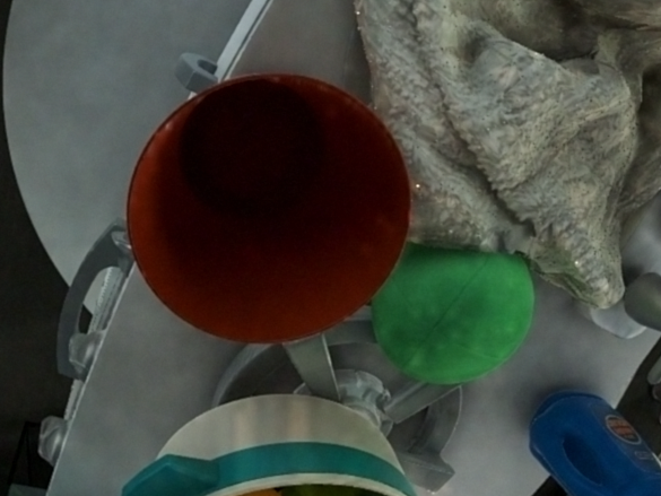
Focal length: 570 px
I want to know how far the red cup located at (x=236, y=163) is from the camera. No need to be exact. 9 in
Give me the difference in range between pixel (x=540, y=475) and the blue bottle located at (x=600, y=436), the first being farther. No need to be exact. 3 in
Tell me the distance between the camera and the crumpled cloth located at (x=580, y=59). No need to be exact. 9 in
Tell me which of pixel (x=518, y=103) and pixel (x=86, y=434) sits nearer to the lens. Pixel (x=518, y=103)
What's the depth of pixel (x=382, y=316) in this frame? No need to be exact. 9 in
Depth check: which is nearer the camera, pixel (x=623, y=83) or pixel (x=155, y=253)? Pixel (x=155, y=253)
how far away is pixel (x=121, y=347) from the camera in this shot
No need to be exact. 10 in
